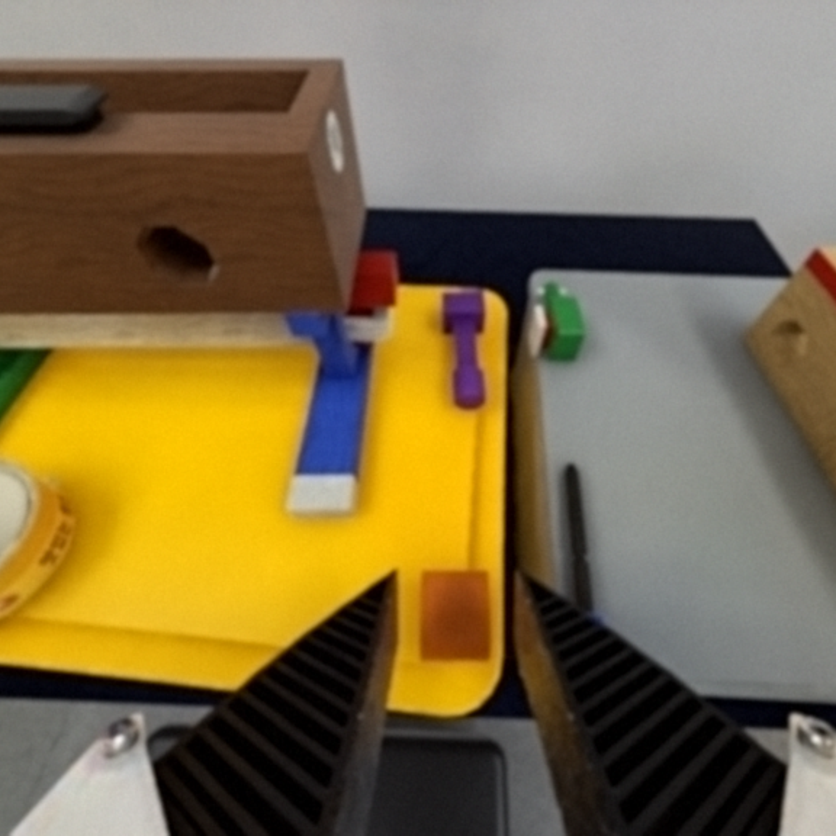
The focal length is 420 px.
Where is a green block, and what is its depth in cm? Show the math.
Pixel: (571, 330)
Edges: (532, 317), (586, 328)
Size in pixels = sqrt((586 - 532)**2 + (328 - 317)**2) = 55 px
Actual size ~ 3.3 cm
Distance from the camera = focal length * actual size / size in pixels = 420 * 3.3 / 55 = 25.2 cm
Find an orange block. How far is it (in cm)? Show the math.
Pixel: (462, 600)
Edges: (419, 616), (490, 616)
Size in pixels = 490 - 419 = 71 px
Actual size ~ 2.8 cm
Distance from the camera = focal length * actual size / size in pixels = 420 * 2.8 / 71 = 16.6 cm
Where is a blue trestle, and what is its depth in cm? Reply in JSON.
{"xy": [343, 443], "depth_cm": 22.9}
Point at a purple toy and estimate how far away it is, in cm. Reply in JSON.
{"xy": [465, 311], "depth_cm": 27.9}
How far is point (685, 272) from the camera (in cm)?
52.9
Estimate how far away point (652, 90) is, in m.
0.533
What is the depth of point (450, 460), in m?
0.239
